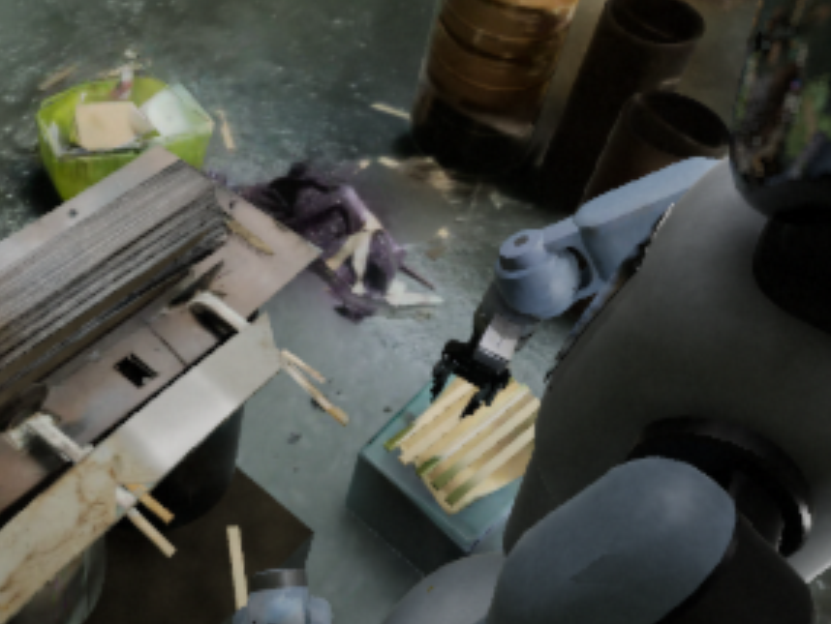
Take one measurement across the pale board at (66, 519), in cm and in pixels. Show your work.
True size ≈ 7.0 cm
Edges: (42, 493), (90, 545)
Size in pixels = √((90 − 42)² + (545 − 493)²) = 71 px
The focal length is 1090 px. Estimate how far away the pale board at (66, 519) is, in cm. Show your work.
Depth = focal length × true size ÷ size in pixels = 1090 × 7.0 ÷ 71 = 107.5 cm
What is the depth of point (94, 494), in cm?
103.1
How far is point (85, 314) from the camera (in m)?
1.12
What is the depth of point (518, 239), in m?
1.26
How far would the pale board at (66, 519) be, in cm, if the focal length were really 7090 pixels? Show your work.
Depth = focal length × true size ÷ size in pixels = 7090 × 7.0 ÷ 71 = 699.0 cm
